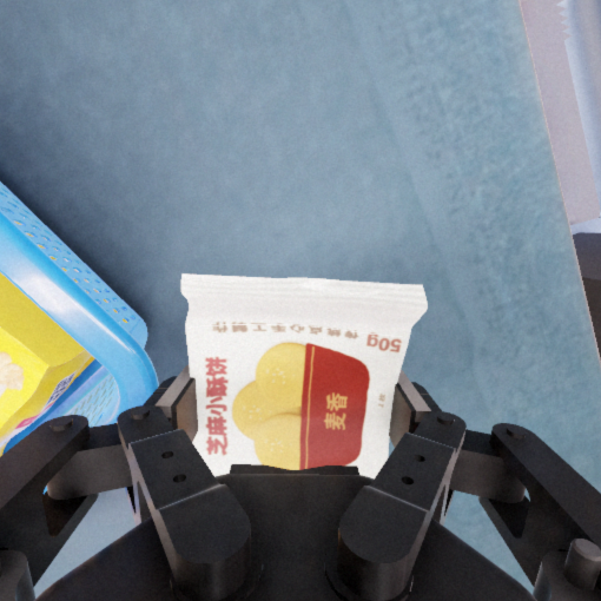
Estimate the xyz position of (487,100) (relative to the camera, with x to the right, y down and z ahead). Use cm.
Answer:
(11.7, -12.4, 23.3)

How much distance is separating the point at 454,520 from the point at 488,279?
0.206 metres

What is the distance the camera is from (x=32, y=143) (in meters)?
0.239

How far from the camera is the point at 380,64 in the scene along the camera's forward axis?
0.229m

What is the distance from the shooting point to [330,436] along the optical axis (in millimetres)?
138

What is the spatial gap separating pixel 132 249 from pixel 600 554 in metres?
0.265

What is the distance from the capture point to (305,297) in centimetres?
14.1

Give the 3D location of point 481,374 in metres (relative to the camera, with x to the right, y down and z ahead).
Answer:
(0.138, 0.056, 0.267)

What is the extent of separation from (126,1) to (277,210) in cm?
14.0

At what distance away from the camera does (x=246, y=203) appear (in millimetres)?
245

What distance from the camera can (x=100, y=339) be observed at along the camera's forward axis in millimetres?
154

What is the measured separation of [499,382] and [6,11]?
39.3 cm

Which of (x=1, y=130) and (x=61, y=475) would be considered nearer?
(x=61, y=475)

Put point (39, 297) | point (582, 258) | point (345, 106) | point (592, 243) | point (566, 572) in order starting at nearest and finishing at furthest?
point (566, 572), point (39, 297), point (345, 106), point (582, 258), point (592, 243)

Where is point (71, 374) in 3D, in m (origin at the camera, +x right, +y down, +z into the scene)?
(-0.147, 0.048, 0.236)

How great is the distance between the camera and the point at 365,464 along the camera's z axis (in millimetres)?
139

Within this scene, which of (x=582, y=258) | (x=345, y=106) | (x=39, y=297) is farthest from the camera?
(x=582, y=258)

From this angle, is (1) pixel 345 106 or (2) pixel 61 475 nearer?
(2) pixel 61 475

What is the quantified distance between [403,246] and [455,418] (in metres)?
0.162

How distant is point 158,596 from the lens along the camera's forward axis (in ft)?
0.175

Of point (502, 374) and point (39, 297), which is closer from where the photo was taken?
point (39, 297)

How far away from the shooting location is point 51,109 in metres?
0.235

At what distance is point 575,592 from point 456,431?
0.138 ft
